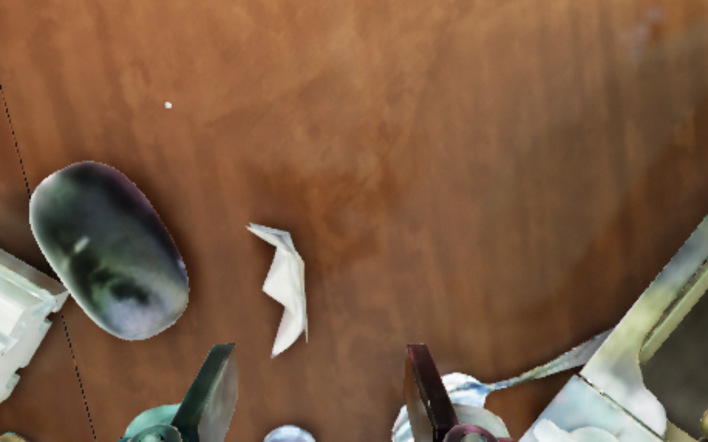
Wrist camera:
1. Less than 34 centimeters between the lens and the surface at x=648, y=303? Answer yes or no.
Yes.
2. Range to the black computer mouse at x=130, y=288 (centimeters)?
19.7 centimeters.
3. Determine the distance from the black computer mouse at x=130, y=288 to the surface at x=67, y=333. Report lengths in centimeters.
7.6 centimeters.
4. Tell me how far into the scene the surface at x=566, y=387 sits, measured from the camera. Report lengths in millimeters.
235 millimeters.
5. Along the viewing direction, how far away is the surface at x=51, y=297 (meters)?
0.209 meters.
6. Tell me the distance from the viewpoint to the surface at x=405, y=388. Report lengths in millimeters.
133 millimeters.
